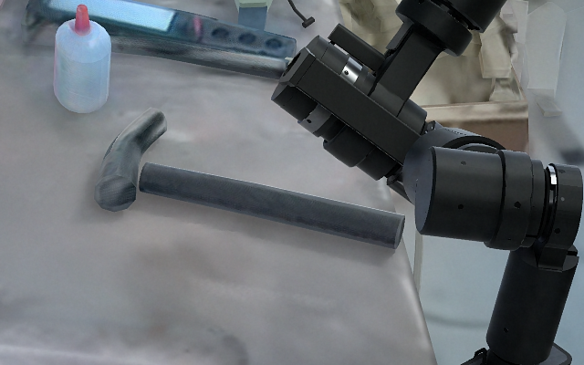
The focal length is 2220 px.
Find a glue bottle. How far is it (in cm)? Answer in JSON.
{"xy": [87, 83], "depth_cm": 222.6}
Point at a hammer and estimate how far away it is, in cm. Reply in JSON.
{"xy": [245, 200], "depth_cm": 212.7}
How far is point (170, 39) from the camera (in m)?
2.30
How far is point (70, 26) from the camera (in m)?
2.21
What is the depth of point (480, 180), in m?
1.46
